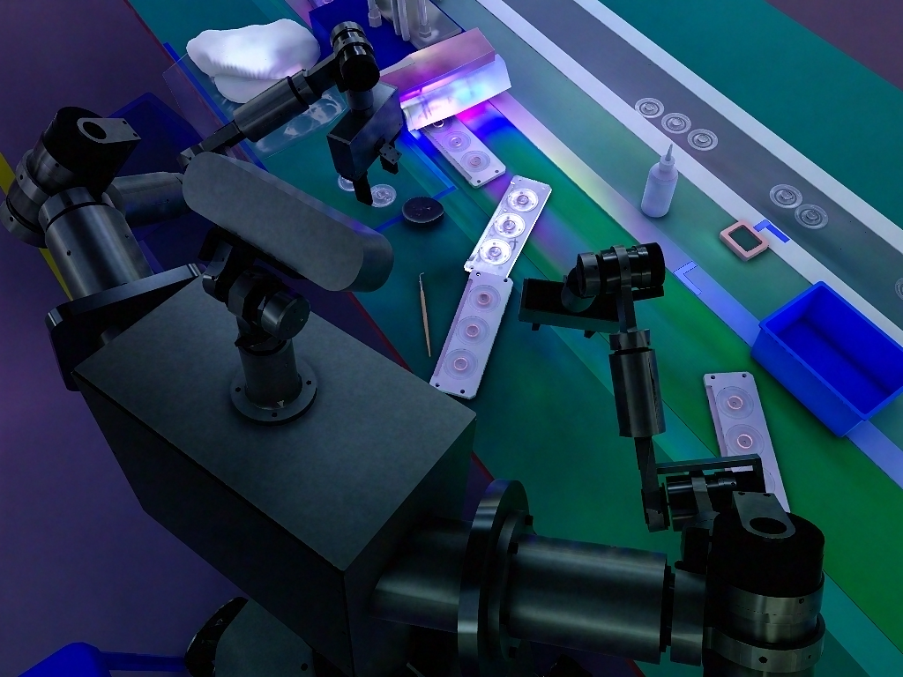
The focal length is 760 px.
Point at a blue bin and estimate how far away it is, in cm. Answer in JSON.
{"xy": [813, 332], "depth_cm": 118.8}
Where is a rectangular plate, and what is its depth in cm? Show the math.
Position in the image: (476, 314)
Endpoints: (450, 326), (493, 341)
Size in the image = √((493 − 450)² + (341 − 326)²) = 46 px
Real size ≈ 7.5 cm
Distance = focal length × real size / size in the image = 760 × 7.5 / 46 = 123.9 cm
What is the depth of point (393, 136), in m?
1.28
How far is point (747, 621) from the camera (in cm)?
52.4
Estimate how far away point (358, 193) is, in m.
1.32
